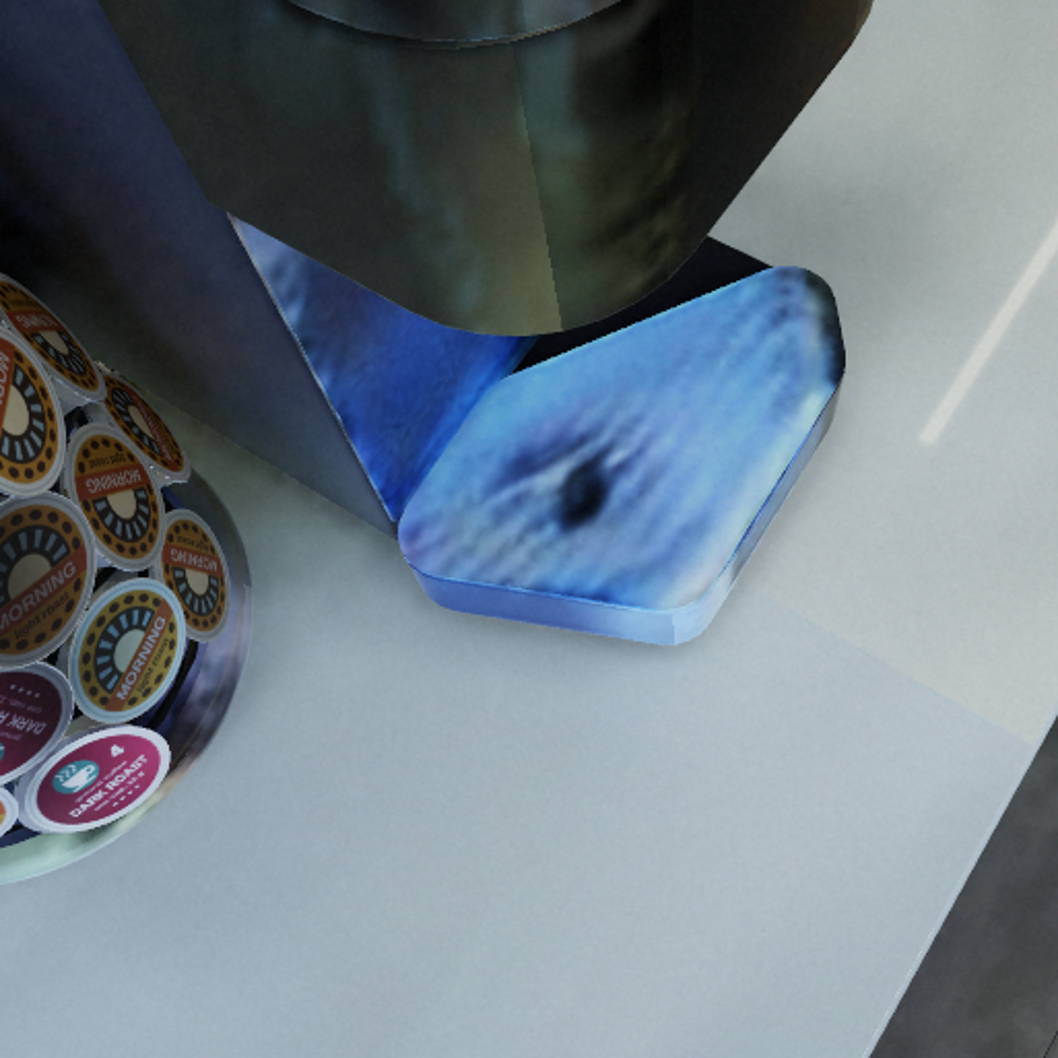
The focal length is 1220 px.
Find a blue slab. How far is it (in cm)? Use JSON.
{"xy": [648, 446], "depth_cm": 47.6}
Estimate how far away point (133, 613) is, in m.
0.411
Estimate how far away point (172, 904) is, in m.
0.466
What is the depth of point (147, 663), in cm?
42.2
